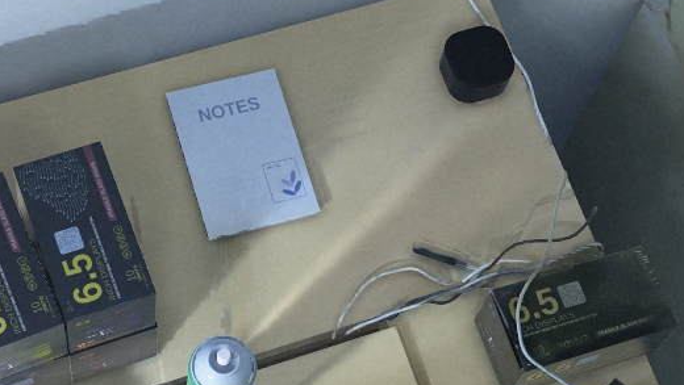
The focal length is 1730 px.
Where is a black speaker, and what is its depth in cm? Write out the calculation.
Location: (471, 76)
Edges: (463, 30), (490, 98)
Size in the image = sqrt((490 - 463)**2 + (98 - 30)**2) = 73 px
True size ~ 8.5 cm
Depth = focal length * true size / size in the image = 1730 * 8.5 / 73 = 201.4 cm
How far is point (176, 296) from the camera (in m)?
1.892
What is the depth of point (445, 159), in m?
1.984
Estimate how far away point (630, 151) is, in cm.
253.4
